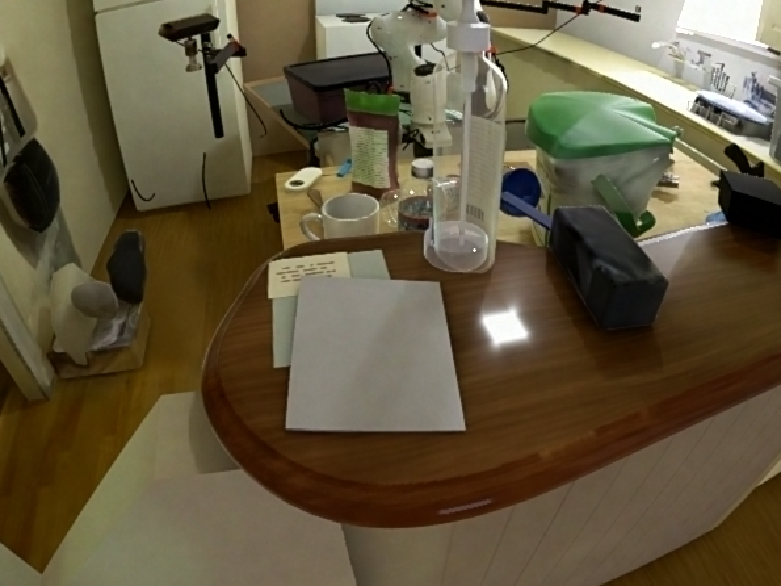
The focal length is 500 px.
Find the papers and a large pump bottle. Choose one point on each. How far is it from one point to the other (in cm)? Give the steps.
Papers: pixel (406, 360), depth ≈ 37.8 cm
Large pump bottle: pixel (471, 164), depth ≈ 40.7 cm
Offset in the image plane ≈ 16.7 cm
Depth offset = 40.7 - 37.8 = 2.9 cm
Straight-line distance = √(offset in the image plane² + depth offset²) = √(16.7² + 2.9²) = 16.9 cm
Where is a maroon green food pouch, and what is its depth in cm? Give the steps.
Location: (366, 141)
Edges: (350, 145), (401, 142)
Apparent size = √((401 - 350)² + (145 - 142)²) = 51 px
Actual size ≈ 9.5 cm
Distance from the camera = focal length × actual size / apparent size = 500 × 9.5 / 51 = 93.1 cm
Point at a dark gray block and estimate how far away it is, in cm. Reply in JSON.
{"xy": [599, 272], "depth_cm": 40.5}
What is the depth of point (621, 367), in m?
0.379
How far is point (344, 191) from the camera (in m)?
0.946
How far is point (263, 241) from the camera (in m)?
2.444
